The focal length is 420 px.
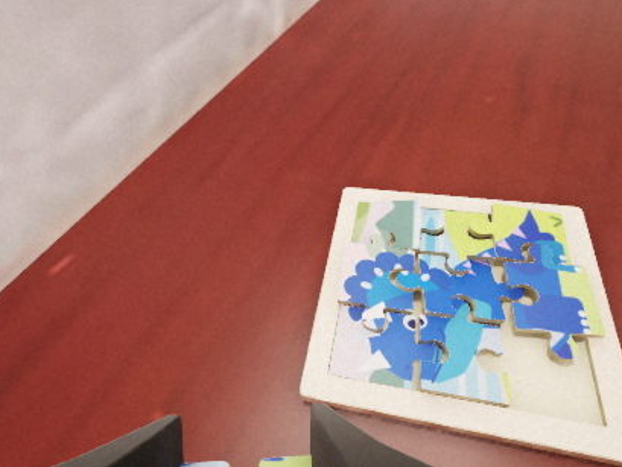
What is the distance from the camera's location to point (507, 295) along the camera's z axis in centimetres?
16.8

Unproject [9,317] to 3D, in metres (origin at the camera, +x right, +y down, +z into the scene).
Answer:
(-0.137, 0.038, 0.182)

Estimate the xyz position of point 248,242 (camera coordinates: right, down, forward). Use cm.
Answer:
(-3.1, 0.5, 20.3)

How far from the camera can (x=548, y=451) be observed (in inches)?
5.40

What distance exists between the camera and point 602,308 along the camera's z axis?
0.538 ft

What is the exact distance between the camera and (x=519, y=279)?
17.0 cm

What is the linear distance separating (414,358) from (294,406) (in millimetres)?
47

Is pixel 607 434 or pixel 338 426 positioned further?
pixel 607 434

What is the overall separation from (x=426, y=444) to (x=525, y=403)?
0.119 feet

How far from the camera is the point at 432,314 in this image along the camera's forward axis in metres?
0.160

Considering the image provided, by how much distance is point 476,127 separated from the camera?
25.1 cm

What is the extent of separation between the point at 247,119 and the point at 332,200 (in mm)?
94

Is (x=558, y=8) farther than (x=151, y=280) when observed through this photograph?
Yes

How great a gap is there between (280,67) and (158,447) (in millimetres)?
289

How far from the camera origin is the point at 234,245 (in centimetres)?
20.2

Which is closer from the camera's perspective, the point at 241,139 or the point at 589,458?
the point at 589,458

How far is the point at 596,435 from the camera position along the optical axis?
5.33 inches
